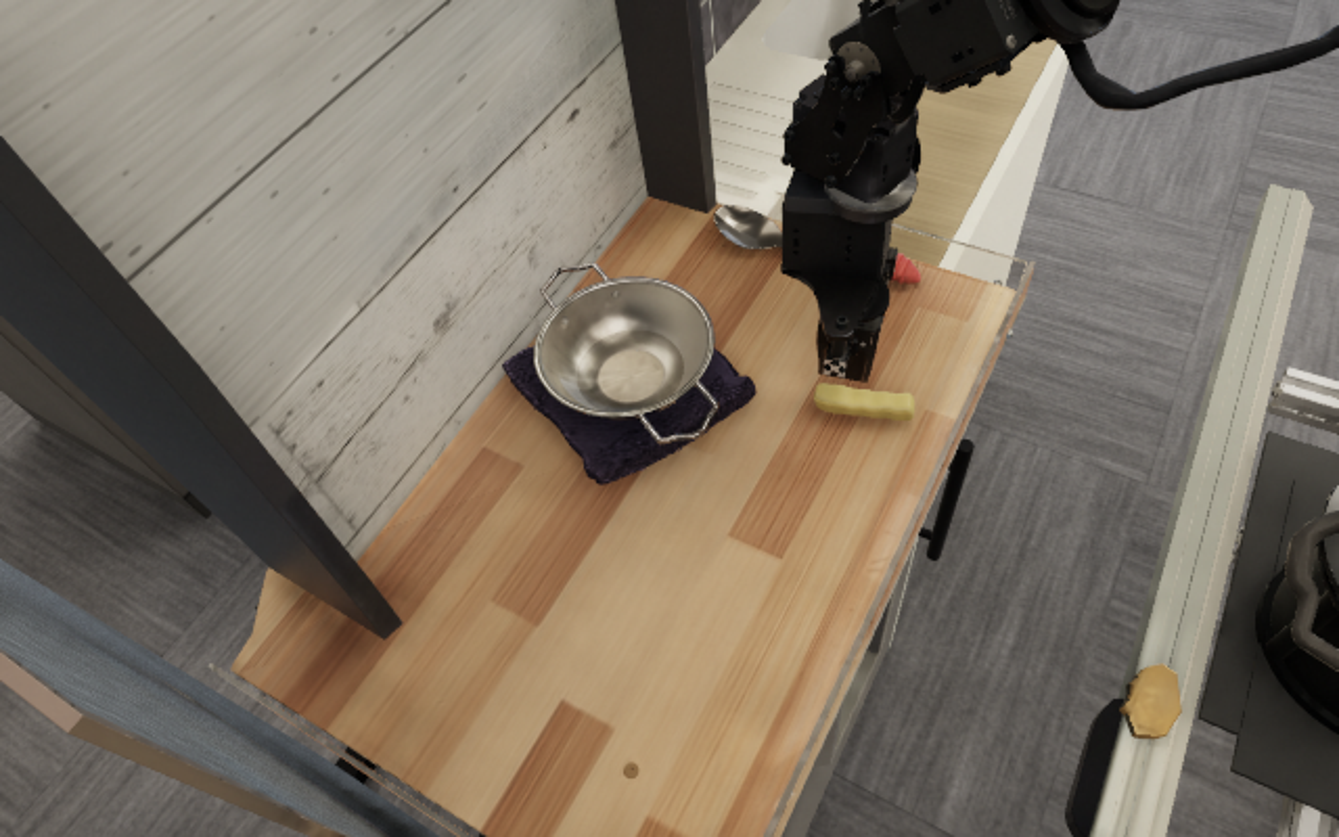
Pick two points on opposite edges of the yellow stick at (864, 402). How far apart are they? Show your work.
Real size ≈ 5.3 cm
Edge pixels: (814, 396), (914, 409)
Apparent size = √((914 − 814)² + (409 − 396)²) = 101 px
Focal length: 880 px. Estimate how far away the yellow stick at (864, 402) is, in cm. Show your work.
Distance = focal length × real size / apparent size = 880 × 5.3 / 101 = 46.2 cm
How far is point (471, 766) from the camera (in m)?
0.398
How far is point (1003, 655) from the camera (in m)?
0.995
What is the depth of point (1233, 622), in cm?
39.1
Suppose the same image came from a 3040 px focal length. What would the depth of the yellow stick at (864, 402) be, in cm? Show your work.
Distance = focal length × real size / apparent size = 3040 × 5.3 / 101 = 159.5 cm
